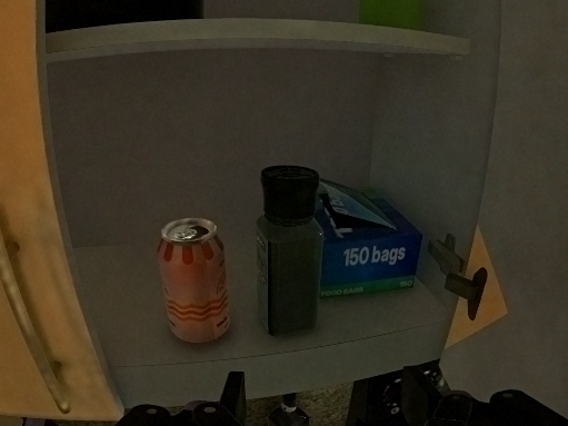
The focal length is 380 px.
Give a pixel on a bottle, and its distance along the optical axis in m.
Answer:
[287, 261], 0.359 m

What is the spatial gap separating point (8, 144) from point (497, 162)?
0.408 meters

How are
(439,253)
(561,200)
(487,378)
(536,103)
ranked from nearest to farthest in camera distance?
1. (561,200)
2. (536,103)
3. (487,378)
4. (439,253)

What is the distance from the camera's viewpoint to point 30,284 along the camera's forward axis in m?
0.267

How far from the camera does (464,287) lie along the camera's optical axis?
1.164 feet

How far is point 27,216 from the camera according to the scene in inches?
9.72

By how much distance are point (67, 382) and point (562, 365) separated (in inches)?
17.03

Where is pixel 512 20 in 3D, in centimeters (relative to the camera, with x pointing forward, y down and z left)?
(26.0, -16.5, -19.9)

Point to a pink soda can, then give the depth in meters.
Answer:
(180, 264), 0.332 meters

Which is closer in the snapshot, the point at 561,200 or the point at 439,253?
the point at 561,200

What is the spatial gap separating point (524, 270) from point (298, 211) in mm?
207

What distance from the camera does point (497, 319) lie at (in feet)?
1.013

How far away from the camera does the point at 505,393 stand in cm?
10.9

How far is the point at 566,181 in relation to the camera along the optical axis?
0.720ft

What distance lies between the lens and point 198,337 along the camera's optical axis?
36.6 centimetres

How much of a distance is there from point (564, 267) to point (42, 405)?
19.67 inches

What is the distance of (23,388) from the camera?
306mm

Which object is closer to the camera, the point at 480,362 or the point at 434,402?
the point at 434,402

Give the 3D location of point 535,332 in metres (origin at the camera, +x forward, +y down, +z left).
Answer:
(0.250, 0.098, -0.200)
